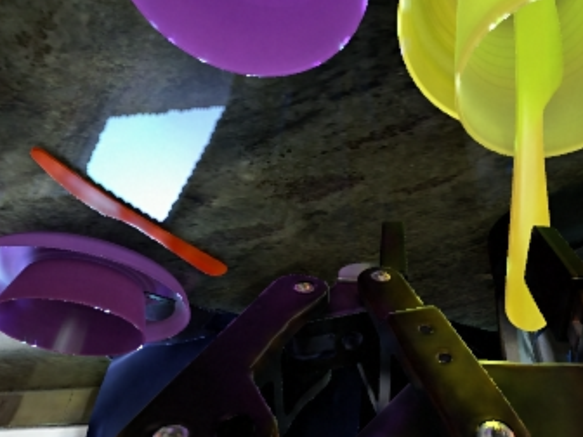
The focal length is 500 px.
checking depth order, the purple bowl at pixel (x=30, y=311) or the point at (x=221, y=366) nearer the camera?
The point at (x=221, y=366).
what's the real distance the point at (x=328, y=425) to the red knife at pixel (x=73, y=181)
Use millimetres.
352 mm.
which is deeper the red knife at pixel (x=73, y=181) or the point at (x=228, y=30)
The red knife at pixel (x=73, y=181).
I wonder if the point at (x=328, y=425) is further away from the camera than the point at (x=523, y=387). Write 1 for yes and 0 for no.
1
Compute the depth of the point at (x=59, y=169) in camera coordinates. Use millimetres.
373 mm.
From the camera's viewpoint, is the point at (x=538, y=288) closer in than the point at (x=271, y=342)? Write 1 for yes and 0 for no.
0
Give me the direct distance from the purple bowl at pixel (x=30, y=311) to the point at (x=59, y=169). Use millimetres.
195 mm.
